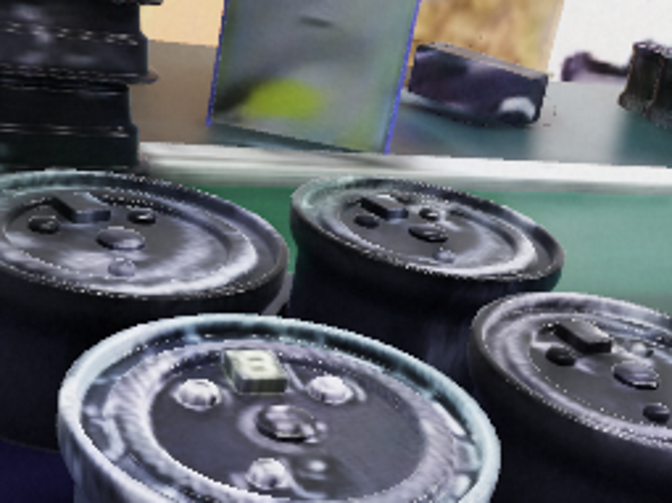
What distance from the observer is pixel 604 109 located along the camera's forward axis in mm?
1242

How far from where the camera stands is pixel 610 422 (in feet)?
0.675

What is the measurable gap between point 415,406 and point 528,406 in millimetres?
23

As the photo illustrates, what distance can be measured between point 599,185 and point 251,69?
0.968 feet

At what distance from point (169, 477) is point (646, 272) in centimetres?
63.0

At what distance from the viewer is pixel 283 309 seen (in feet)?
1.029

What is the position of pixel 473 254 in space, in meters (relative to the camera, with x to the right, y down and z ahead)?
(0.035, 0.001, 0.285)

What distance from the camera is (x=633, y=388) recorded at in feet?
0.742

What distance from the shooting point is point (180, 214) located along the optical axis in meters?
0.269

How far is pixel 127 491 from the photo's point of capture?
0.159 meters

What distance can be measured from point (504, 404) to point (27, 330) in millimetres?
92

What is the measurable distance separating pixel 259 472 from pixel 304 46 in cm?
69.1

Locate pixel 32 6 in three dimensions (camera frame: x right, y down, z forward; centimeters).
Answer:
(-16.8, -13.7, 66.0)

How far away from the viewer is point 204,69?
1.030 m

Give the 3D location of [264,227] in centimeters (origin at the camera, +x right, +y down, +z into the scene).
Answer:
(-1.6, -0.5, 26.5)

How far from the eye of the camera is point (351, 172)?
0.799 m

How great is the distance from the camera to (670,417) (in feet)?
0.710
